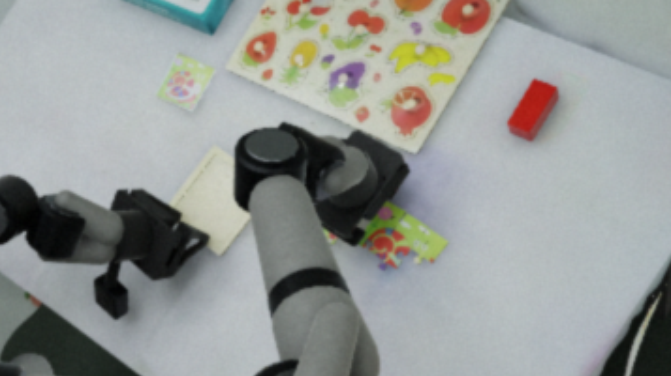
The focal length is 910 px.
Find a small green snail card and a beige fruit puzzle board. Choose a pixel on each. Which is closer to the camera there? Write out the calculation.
Small green snail card: pixel (183, 87), depth ≈ 119.2 cm
Beige fruit puzzle board: pixel (367, 115), depth ≈ 106.5 cm
Compare the depths: 106.5 < 119.2
Closer to the camera: beige fruit puzzle board
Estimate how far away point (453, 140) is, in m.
1.021
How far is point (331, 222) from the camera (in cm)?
94.2
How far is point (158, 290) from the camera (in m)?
1.137
